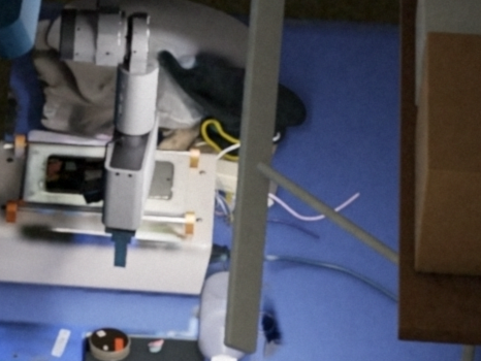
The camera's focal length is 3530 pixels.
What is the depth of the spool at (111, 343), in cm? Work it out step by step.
Physical size: about 5.0 cm
Endpoints: (89, 343), (130, 343)
Size in the image = 130 - 89 = 41 px
Distance = focal length * physical size / size in the image = 3530 * 5.0 / 41 = 430.5 cm
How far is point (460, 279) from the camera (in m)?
3.46
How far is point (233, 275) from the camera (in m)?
3.86
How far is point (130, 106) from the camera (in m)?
4.07
